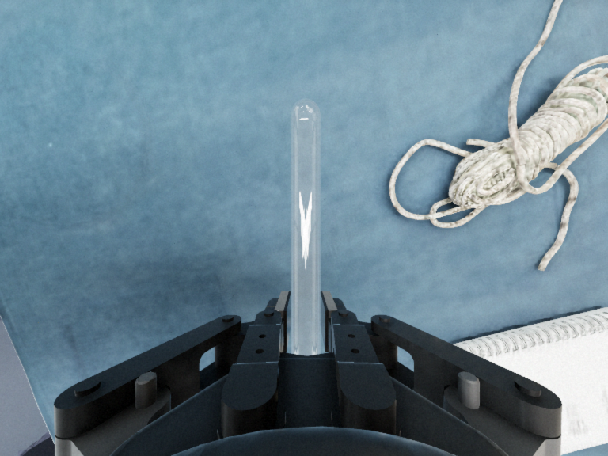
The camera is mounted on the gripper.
the glass test tube at pixel x=306, y=138 depth (from camera): 0.132 meters
lens-to-spot at pixel x=222, y=228 distance: 0.220 meters
line length the spot at pixel x=477, y=297 to the glass test tube at pixel x=306, y=138: 0.247 meters
deeper object, the spot at pixel x=582, y=108 vs the spot at pixel x=584, y=254: The spot at pixel x=584, y=254
the spot at pixel x=162, y=210 depth estimate: 0.217 meters
the spot at pixel x=142, y=130 camera depth: 0.208 meters
